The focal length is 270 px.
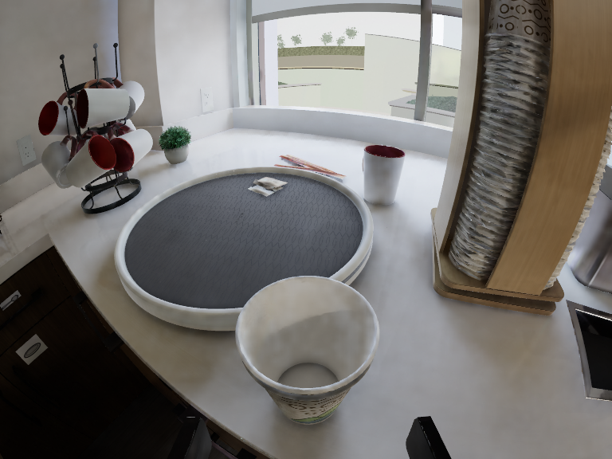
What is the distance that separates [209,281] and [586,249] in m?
0.65

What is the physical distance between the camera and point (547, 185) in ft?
0.65

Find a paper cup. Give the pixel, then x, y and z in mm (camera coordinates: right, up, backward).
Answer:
[339, 343], at (28, -94, -204)

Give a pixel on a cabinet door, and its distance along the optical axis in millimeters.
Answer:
[62, 358], 502 millimeters

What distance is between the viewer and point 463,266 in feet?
1.03

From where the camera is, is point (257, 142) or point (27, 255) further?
point (257, 142)

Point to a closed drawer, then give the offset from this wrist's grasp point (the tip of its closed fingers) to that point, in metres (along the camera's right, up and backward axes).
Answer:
[24, 287], offset (-0.716, -0.064, -0.296)

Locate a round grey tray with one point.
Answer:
[186, 278]

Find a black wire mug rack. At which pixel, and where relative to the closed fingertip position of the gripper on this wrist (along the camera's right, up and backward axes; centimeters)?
[114,205], offset (-47.8, 14.3, -44.7)

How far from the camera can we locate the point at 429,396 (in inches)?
8.27

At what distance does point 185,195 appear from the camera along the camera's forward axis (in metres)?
0.54

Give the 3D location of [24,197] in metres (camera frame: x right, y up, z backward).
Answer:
(-1.174, 0.135, -0.661)

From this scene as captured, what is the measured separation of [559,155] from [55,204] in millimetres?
1151

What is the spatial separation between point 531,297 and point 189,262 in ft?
1.60

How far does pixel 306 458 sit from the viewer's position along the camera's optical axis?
16.7cm

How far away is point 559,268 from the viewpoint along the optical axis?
0.25m

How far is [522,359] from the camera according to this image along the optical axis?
22.2cm

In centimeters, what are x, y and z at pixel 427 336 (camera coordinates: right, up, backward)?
(14.2, -12.5, -27.3)

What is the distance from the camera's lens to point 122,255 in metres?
0.35

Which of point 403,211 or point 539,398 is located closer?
point 539,398

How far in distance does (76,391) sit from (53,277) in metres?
0.43

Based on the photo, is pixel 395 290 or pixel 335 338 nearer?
pixel 335 338
